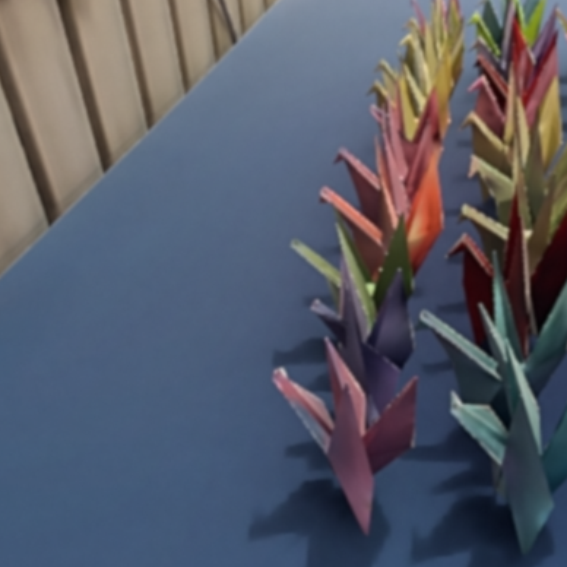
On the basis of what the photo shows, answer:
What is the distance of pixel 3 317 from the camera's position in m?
0.350

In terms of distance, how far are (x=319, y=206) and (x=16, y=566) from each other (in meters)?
0.271

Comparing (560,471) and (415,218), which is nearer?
(560,471)

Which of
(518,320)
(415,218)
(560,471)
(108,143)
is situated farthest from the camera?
(108,143)

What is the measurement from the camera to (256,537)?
0.223 m

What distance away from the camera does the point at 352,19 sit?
0.759 metres

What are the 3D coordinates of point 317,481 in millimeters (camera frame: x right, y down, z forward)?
(12, 73, 241)

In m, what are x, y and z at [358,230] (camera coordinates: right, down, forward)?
(0.034, -0.024, 0.319)

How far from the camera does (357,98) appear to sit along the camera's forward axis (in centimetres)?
56.2

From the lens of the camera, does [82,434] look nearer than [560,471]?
No

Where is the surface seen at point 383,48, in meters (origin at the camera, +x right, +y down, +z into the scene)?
(0.090, -0.214, 0.661)

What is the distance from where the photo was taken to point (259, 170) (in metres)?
0.471

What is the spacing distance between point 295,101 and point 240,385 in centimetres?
34.4

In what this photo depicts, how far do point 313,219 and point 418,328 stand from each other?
0.598 ft

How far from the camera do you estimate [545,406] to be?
0.264m

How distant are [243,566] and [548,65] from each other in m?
0.316

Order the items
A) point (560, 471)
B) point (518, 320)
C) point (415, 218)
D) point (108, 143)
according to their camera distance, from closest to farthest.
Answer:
point (560, 471), point (518, 320), point (415, 218), point (108, 143)

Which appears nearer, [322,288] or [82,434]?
[82,434]

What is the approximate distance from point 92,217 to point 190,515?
0.260 meters

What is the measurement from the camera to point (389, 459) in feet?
0.719

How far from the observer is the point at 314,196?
43.0 centimetres

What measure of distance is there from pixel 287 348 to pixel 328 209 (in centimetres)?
13.1

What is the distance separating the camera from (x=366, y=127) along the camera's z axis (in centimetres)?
51.1
